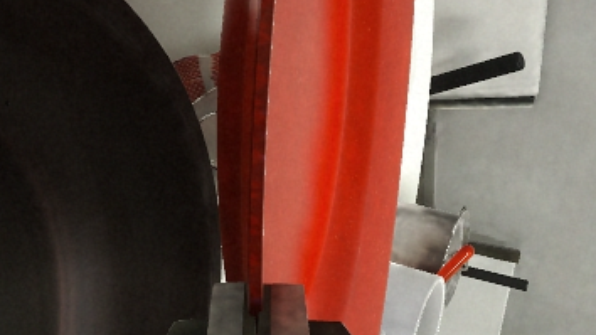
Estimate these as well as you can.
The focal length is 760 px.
Is it the case that pixel column 319, row 292 lies farther from the camera than pixel column 135, row 53? Format: JSON
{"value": true}
Give me the range from the camera to pixel column 145, row 228. (Unit: inches) Format: JSON
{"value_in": 11.9}
Estimate how far pixel column 117, row 81 lies from pixel column 319, row 292 in the physical scene. (Unit: inches) Format: JSON
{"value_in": 4.0}
Which has the larger depth value, pixel column 287, row 135 or pixel column 532, row 98? Format: JSON
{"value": "pixel column 532, row 98"}
